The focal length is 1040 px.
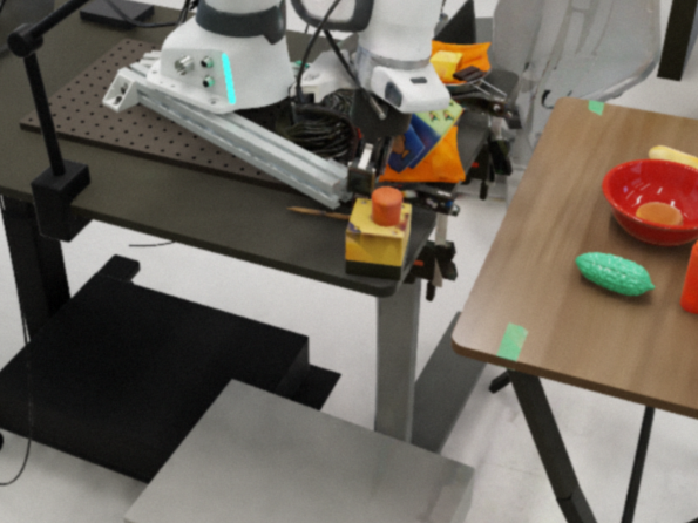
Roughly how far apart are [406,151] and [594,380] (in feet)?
1.289

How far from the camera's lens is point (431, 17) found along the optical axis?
118.4cm

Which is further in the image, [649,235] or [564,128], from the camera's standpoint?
[564,128]

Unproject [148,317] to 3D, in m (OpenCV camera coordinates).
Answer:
(-0.388, 0.108, 2.010)

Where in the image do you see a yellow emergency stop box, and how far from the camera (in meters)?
[386, 239], 1.238 meters

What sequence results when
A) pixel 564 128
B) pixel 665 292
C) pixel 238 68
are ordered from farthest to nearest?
pixel 564 128, pixel 238 68, pixel 665 292

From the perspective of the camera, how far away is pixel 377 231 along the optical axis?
1.243 metres

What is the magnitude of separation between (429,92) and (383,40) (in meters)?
0.080

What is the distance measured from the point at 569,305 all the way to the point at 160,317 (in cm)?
96.6

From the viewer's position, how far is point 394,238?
123.5 centimetres

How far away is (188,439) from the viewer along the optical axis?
1.765m

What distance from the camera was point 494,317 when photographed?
126.3 cm

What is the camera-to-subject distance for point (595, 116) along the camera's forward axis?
5.366 feet

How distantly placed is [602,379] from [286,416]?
748 millimetres

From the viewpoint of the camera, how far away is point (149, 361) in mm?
1914

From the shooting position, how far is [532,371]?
1.205 metres

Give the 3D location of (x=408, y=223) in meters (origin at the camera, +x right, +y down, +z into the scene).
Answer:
(0.073, -0.047, 1.281)

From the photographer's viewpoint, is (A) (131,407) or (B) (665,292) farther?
(A) (131,407)

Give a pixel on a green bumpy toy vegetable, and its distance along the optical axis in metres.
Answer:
(618, 279), 1.275 metres
